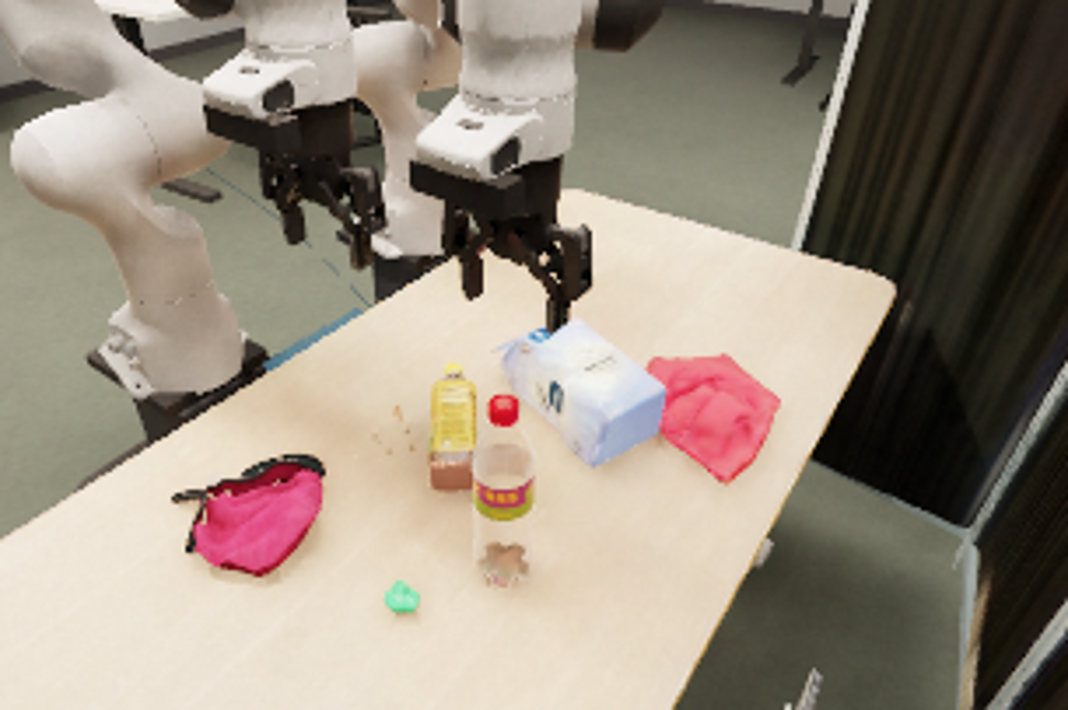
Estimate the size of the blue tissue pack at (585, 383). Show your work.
True size ≈ 21.5 cm
Edges: (533, 328), (640, 442)
Size in pixels = √((640 − 533)² + (442 − 328)²) = 156 px
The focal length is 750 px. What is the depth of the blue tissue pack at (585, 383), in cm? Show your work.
Depth = focal length × true size / size in pixels = 750 × 21.5 / 156 = 103.4 cm
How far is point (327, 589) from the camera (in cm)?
78.7
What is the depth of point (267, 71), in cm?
59.8
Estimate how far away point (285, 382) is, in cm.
107.2
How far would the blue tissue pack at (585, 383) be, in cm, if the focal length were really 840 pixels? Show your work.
Depth = focal length × true size / size in pixels = 840 × 21.5 / 156 = 115.8 cm
